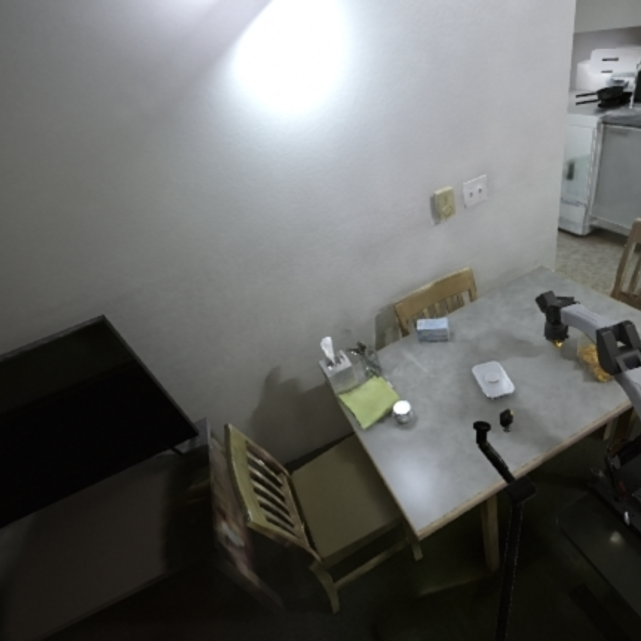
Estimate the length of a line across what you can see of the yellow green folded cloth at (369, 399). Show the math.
Physical size: about 19.7 cm
Edge pixels: (351, 412), (391, 385)
Size in the image = sqrt((391 - 351)^2 + (412 - 385)^2) = 48 px
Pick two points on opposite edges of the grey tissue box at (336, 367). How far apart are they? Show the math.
Physical size: about 23.8 cm
Edge pixels: (322, 341), (349, 391)
Size in the image = sqrt((349 - 322)^2 + (391 - 341)^2) = 57 px
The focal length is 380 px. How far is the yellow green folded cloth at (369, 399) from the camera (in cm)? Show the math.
Distance = focal length * physical size / size in the image = 380 * 19.7 / 48 = 156.0 cm
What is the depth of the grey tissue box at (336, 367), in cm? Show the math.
Distance = focal length * physical size / size in the image = 380 * 23.8 / 57 = 158.7 cm
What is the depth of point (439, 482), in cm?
119.3
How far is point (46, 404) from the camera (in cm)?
129.5
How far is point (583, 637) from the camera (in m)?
1.389
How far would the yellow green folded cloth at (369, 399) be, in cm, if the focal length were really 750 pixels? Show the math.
Distance = focal length * physical size / size in the image = 750 * 19.7 / 48 = 307.8 cm
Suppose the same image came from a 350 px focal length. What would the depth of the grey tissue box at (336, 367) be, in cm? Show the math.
Distance = focal length * physical size / size in the image = 350 * 23.8 / 57 = 146.1 cm
